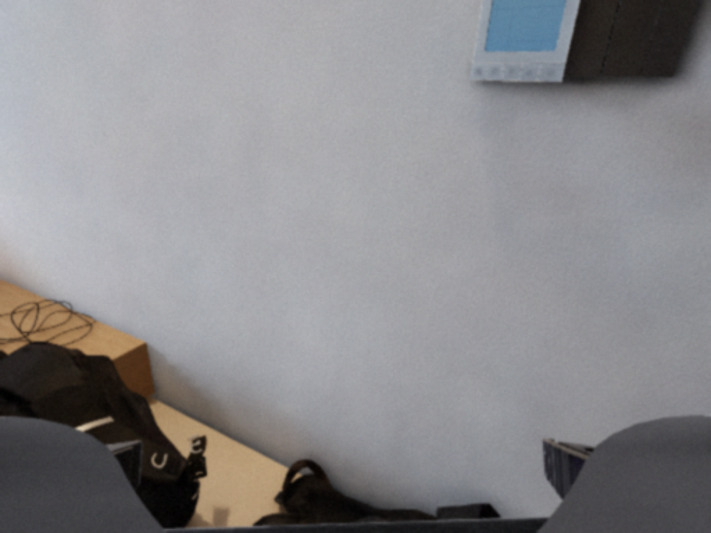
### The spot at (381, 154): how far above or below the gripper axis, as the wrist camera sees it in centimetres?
Up: 24.4 cm

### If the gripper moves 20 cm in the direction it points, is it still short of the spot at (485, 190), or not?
Yes

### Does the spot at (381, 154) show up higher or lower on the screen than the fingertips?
Higher

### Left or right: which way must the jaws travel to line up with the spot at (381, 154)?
Right

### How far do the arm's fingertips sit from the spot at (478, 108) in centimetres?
41.3 cm

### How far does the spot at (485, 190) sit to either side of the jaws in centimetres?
Right: 15.1 cm

